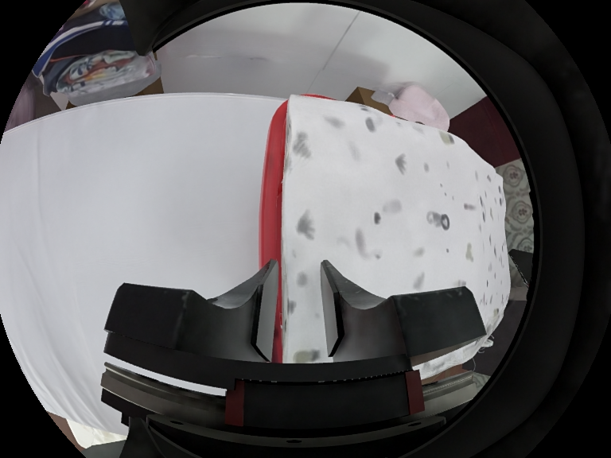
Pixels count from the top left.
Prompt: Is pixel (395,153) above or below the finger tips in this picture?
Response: Above.

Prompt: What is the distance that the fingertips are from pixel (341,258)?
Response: About 0.044 m.

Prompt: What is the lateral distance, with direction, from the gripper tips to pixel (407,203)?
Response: Right by 0.106 m.

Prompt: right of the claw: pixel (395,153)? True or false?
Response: True.

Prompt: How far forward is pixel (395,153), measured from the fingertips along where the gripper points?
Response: About 0.100 m.

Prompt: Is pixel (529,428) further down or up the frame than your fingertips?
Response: Down.

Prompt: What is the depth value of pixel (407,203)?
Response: About 0.198 m.

